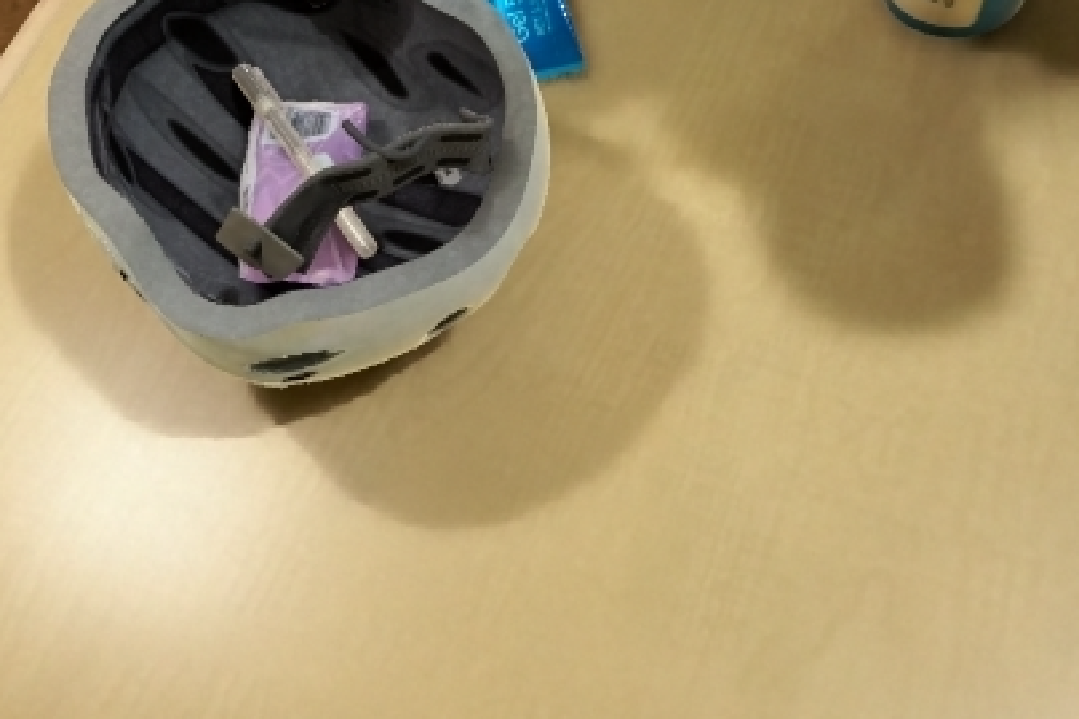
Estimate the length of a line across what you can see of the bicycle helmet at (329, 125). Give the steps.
Real size ~ 20.7 cm
Edge pixels: (104, 253), (509, 25)
Apparent size = sqrt((509 - 104)**2 + (253 - 25)**2) = 465 px
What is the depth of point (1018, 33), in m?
0.63
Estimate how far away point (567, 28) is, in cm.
68.0
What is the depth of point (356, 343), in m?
0.52
